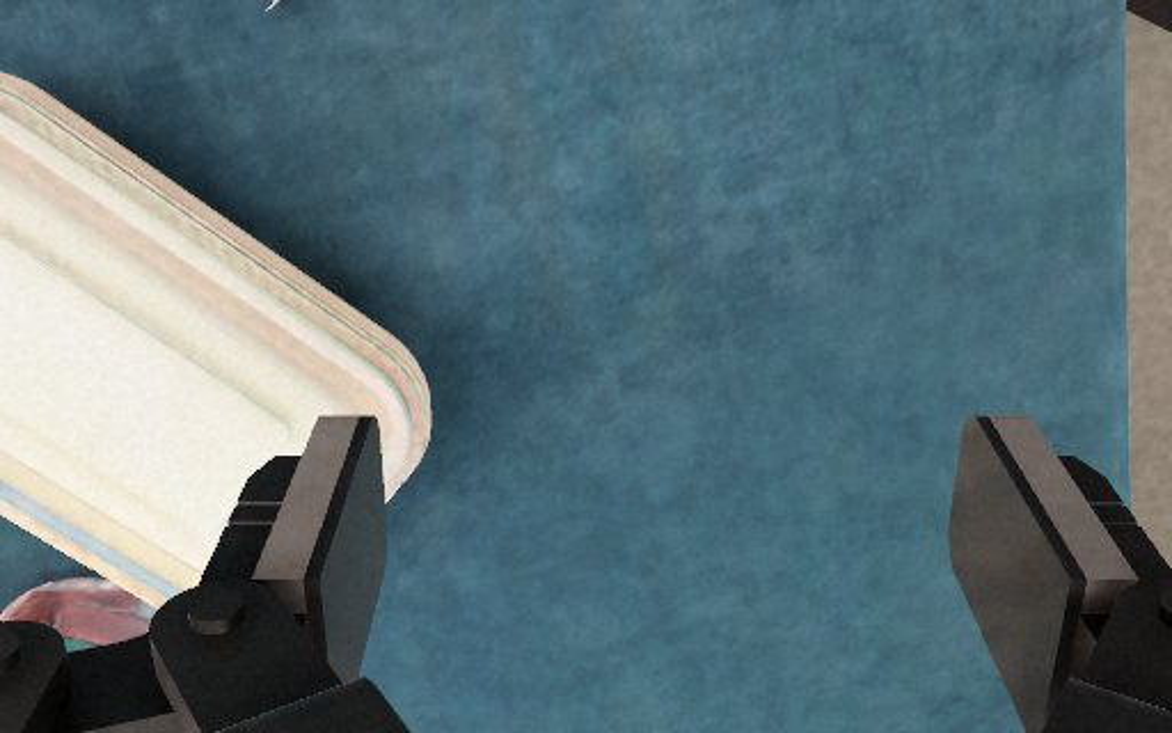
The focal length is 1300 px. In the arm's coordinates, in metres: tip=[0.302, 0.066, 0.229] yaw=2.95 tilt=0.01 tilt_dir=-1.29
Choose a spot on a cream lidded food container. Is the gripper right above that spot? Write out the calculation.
Cream lidded food container: pixel (101, 145)
Spot straight below the gripper: (621, 33)
Error right in the picture ≈ -0.151 m
Error up in the picture ≈ -0.019 m
Picture right, in the arm's axes = (cos(yaw), sin(yaw)) = (cos(2.95), sin(2.95)) = (-0.982, 0.190)
Picture up, in the arm's axes = (-sin(yaw), cos(yaw)) = (-0.190, -0.982)
Move = error right × picture right + error up × picture up = -0.151 × (-0.982, 0.190) + (-0.019) × (-0.190, -0.982) = (0.152, -0.010) m
Target = tip + move = (0.302, 0.066) + (0.152, -0.010) = (0.454, 0.056) m
Length of the move = √(0.152² + (-0.010)²) = 0.152 m
Lined up (within 0.02 m)? 0.152 ≥ 0.02, so no
